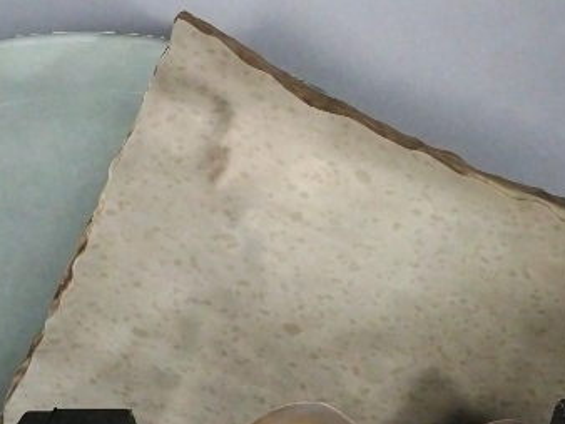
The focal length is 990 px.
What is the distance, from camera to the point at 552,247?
0.169 m

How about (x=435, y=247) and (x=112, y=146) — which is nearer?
(x=435, y=247)

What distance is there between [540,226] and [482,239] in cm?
1.0

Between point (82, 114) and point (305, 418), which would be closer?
point (305, 418)

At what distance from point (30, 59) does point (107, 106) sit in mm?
20

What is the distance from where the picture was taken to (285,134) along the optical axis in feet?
0.546

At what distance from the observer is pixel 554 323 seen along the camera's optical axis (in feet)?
0.568

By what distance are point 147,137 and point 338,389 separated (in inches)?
2.18

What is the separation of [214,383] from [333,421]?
2.28 inches

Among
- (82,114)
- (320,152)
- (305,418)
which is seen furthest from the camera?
(82,114)

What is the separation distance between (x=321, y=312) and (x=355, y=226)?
0.055 feet

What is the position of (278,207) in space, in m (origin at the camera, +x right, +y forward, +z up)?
(-0.001, 0.170, 0.001)

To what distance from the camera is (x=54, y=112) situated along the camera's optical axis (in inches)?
7.80

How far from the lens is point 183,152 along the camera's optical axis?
168 millimetres

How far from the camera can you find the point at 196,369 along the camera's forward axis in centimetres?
17.8

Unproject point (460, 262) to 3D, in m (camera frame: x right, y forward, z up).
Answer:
(0.031, 0.171, -0.009)

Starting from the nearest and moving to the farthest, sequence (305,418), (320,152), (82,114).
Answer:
(305,418)
(320,152)
(82,114)

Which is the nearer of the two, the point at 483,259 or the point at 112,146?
the point at 483,259

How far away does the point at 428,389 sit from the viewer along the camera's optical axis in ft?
0.580

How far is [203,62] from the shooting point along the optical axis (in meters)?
0.164

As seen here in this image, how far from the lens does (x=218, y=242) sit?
172mm

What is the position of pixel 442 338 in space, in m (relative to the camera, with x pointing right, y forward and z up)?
(0.028, 0.174, -0.022)
